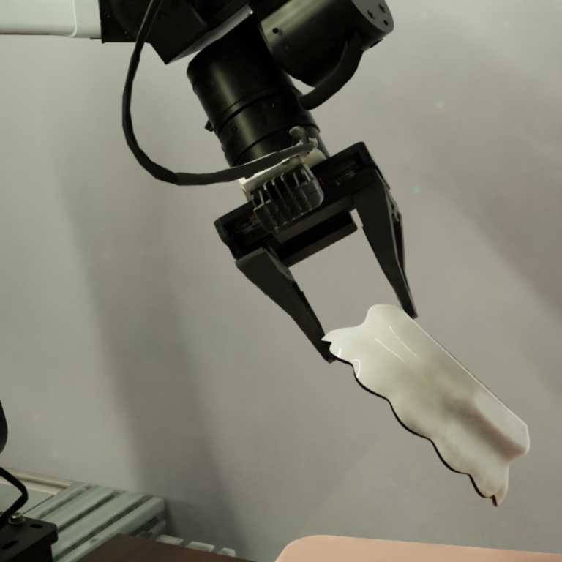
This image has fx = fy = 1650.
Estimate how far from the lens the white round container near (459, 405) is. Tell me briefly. 90.3 centimeters, roughly.
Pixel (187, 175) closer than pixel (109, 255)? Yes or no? yes
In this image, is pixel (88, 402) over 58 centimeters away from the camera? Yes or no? yes
